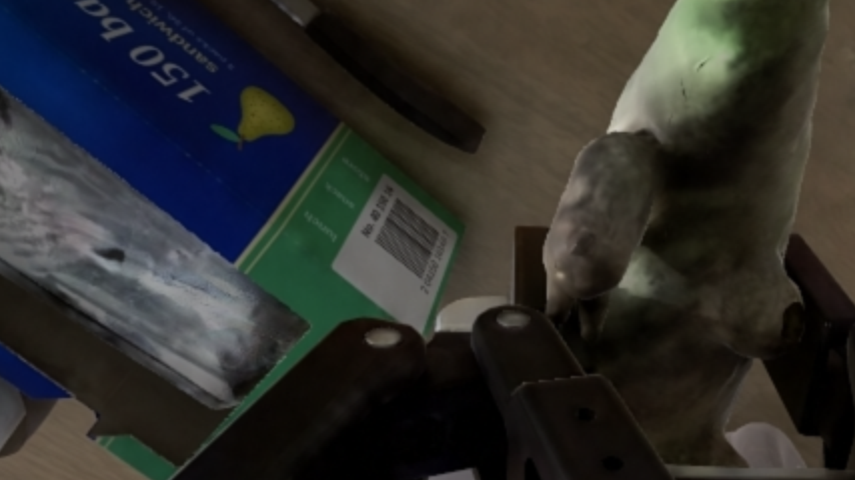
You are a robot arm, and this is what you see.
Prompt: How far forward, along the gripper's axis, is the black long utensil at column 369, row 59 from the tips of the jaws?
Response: Around 14 cm.

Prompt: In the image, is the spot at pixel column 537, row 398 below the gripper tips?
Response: Yes.

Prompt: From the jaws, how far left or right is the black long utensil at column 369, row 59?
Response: Left: 7 cm.

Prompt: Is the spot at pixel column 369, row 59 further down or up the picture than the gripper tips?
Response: Up.

